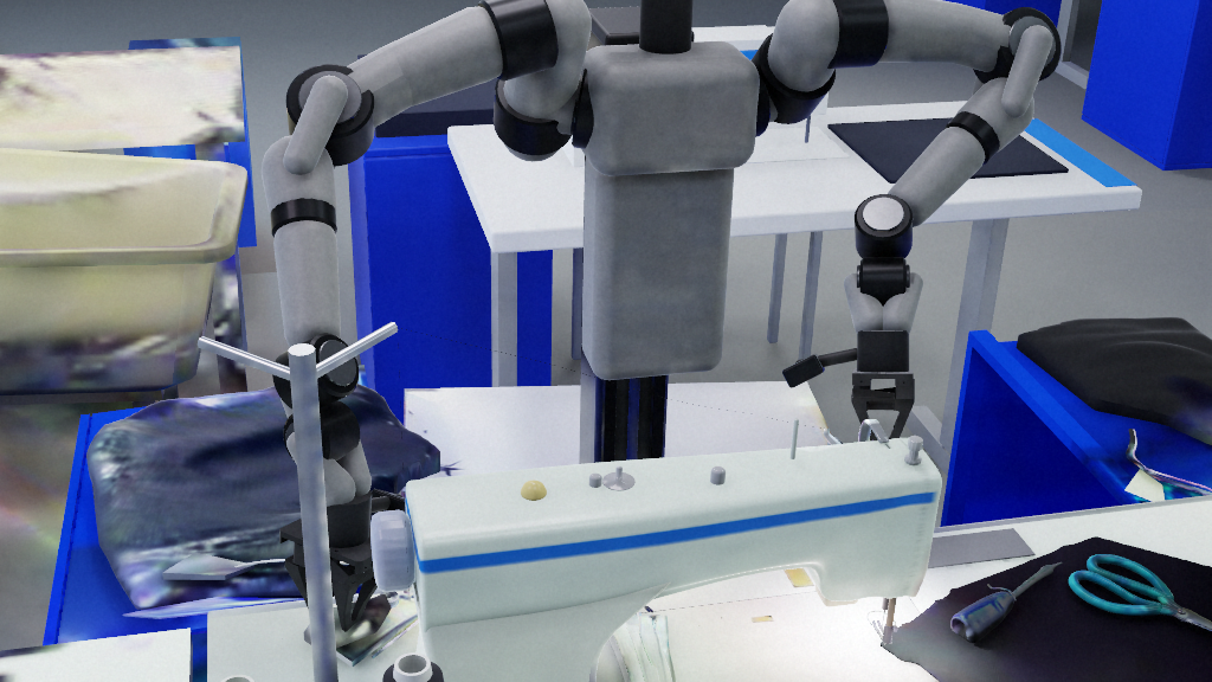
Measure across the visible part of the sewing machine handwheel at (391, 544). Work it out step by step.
Real size ≈ 7.2 cm
Edges: (389, 510), (396, 591)
Size in pixels = √((396 − 389)² + (591 − 510)²) = 81 px
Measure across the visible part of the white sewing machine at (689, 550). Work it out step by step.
Real size ≈ 49.6 cm
Edges: (414, 595), (937, 510)
Size in pixels = √((937 − 414)² + (595 − 510)²) = 530 px
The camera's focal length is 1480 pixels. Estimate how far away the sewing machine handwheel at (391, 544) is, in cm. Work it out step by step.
Distance from the camera = focal length × real size / size in pixels = 1480 × 7.2 / 81 = 131.6 cm
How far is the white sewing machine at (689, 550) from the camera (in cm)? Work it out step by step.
Distance from the camera = focal length × real size / size in pixels = 1480 × 49.6 / 530 = 138.5 cm
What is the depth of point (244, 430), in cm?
184.5
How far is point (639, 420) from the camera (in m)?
2.02
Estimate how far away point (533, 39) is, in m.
1.55
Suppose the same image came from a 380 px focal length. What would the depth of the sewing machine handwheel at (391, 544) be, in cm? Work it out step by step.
Distance from the camera = focal length × real size / size in pixels = 380 × 7.2 / 81 = 33.8 cm
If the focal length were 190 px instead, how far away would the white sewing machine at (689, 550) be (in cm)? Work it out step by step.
Distance from the camera = focal length × real size / size in pixels = 190 × 49.6 / 530 = 17.8 cm
